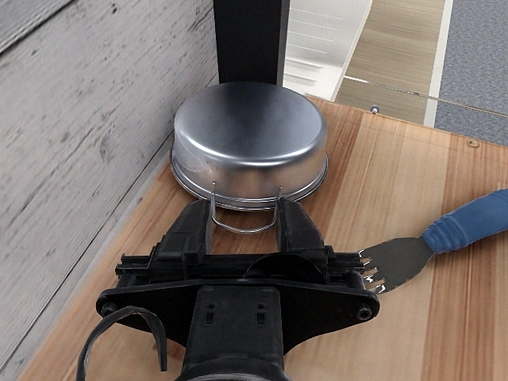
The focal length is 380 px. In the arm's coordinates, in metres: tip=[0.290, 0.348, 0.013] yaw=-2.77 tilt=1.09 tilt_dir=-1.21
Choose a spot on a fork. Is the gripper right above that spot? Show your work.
Fork: at (489, 211)
Going straight down, the gripper lands at: (245, 239)
Offset right in the picture ≈ 0.134 m
Offset up in the picture ≈ 0.008 m
Picture right, in the arm's axes = (cos(yaw), sin(yaw)) = (cos(-2.77), sin(-2.77)) = (-0.932, -0.363)
Picture up, in the arm's axes = (-sin(yaw), cos(yaw)) = (0.363, -0.932)
Move = offset right * picture right + offset up * picture up = 0.134 * (-0.932, -0.363) + 0.008 * (0.363, -0.932) = (-0.122, -0.056) m
New position = tip + move = (0.290, 0.348) + (-0.122, -0.056) = (0.168, 0.292) m
Length of the move = sqrt((-0.122)^2 + (-0.056)^2) = 0.134 m
Lined up (within 0.02 m)? 0.134 >= 0.02, so no
